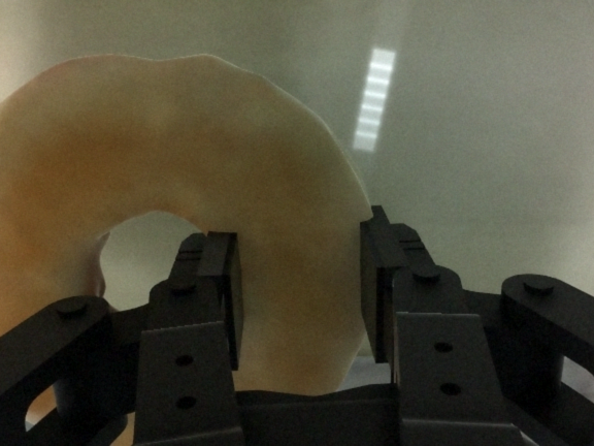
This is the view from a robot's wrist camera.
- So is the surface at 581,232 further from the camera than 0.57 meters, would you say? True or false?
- false
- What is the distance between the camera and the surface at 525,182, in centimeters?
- Somewhere near 24.5 centimeters.
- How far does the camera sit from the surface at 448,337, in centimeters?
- That's 8.7 centimeters.
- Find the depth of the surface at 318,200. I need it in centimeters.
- The depth is 13.8 centimeters.
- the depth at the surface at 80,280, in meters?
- Maybe 0.143 meters.
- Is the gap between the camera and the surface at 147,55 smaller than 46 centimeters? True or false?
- true
